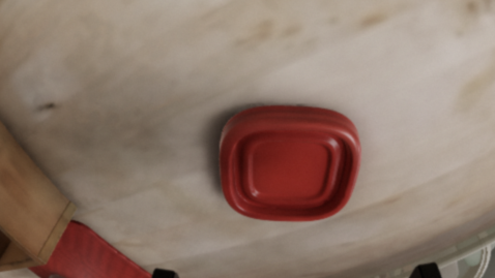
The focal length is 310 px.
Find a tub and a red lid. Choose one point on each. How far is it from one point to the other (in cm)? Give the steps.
Tub: pixel (479, 269), depth: about 24.8 cm
Red lid: pixel (310, 171), depth: about 14.7 cm
Difference in the image plane: about 25.3 cm
Depth difference = 24.8 - 14.7 = 10.1 cm
Straight-line distance = sqrt(difference in the image plane^2 + depth difference^2) = sqrt(25.3^2 + 10.1^2) = 27.2 cm
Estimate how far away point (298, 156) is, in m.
0.14
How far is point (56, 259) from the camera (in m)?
0.21
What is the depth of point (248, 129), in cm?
12.8
